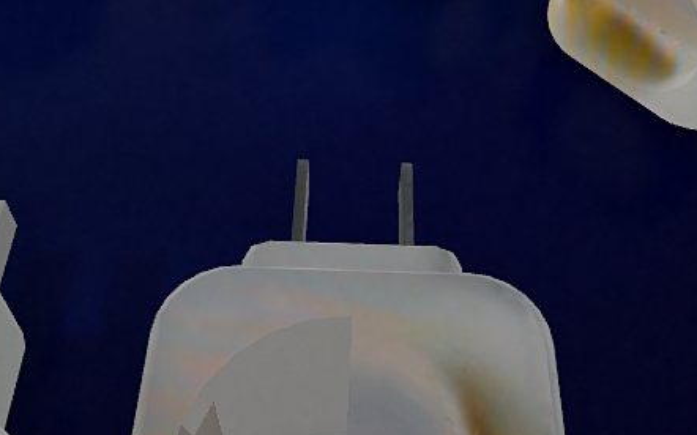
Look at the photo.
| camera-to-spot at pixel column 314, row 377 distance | 3.3 inches |
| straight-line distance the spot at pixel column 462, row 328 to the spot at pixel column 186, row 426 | 0.9 inches |
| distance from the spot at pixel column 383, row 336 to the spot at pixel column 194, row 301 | 0.6 inches |
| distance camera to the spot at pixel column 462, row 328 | 3.1 inches |
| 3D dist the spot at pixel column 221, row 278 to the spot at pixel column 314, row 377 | 0.5 inches |
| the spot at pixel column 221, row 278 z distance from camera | 3.2 inches |
